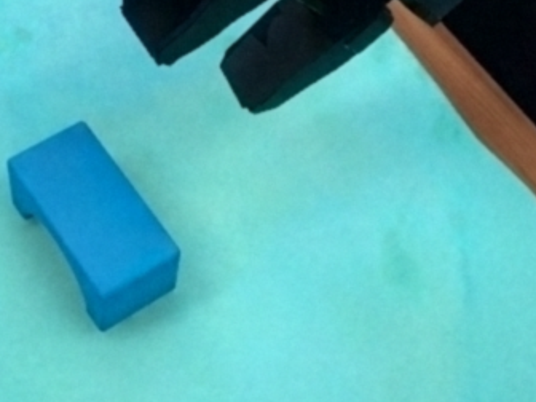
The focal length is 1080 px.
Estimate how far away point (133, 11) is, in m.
0.31
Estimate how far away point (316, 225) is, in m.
0.38
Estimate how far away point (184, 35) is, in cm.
28.9
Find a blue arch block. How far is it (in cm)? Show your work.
Location: (74, 212)
Edges: (38, 142), (149, 304)
Apparent size = √((149 − 38)² + (304 − 142)²) = 196 px
True size ≈ 6.4 cm
Depth = focal length × true size ÷ apparent size = 1080 × 6.4 ÷ 196 = 35.3 cm
